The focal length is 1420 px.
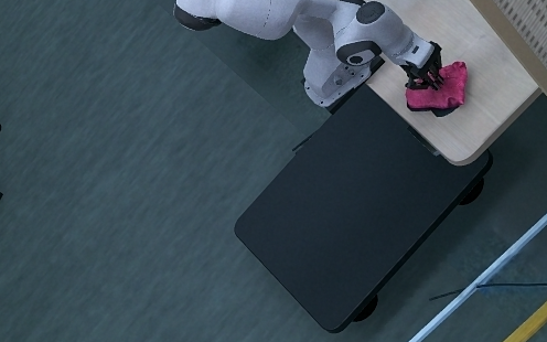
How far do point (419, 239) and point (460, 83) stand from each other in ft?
2.403

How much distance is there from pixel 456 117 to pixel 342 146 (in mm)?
997

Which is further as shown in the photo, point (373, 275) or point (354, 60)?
point (373, 275)

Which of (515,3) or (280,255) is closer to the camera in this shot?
(515,3)

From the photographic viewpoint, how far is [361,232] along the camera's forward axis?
4.344 metres

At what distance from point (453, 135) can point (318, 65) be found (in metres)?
0.452

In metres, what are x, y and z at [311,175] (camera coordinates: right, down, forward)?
(0.123, 0.016, 4.579)

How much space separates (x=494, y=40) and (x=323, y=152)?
3.499 feet

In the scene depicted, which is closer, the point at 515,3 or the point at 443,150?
the point at 515,3

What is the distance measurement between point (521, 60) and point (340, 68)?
4.268ft

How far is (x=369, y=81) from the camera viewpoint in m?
3.835

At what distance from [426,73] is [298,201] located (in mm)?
1098

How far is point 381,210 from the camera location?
4.341 metres

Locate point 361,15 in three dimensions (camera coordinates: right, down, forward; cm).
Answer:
(20.9, -37.0, 339.3)

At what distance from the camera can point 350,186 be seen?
4.460 metres

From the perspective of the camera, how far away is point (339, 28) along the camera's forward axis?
347.1cm

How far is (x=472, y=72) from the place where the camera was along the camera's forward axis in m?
3.640

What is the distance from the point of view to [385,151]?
14.589 feet

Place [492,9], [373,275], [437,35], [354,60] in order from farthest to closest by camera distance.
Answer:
[373,275] > [437,35] > [354,60] > [492,9]

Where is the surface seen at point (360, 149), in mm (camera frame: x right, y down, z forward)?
(275, -68, 4513)

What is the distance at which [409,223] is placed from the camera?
425.2 cm

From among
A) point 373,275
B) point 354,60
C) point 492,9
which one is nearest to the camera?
point 492,9

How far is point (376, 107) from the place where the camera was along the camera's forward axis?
14.963 ft
